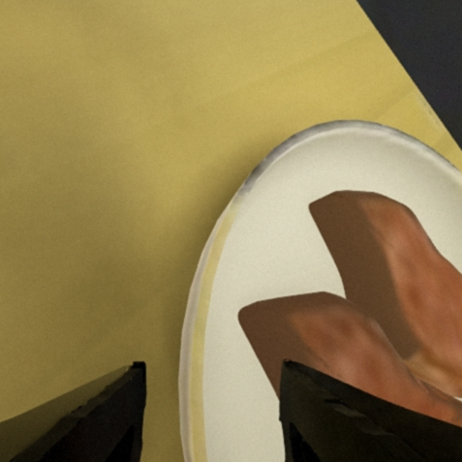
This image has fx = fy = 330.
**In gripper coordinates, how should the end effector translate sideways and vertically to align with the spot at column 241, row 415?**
Move 0.4 in to the right and 1.3 in down.

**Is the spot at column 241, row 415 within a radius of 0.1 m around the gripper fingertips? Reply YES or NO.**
YES

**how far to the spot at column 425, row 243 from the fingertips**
5.0 in from the fingertips.

